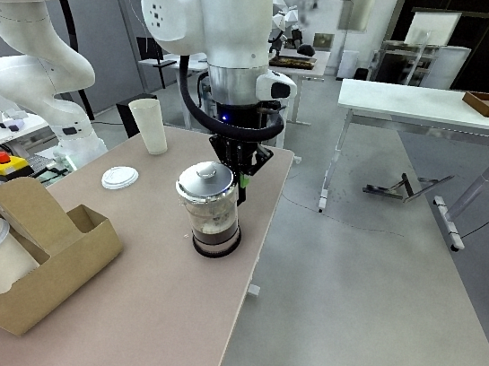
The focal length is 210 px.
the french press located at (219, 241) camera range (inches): 15
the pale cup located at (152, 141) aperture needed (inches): 3
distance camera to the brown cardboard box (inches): 13
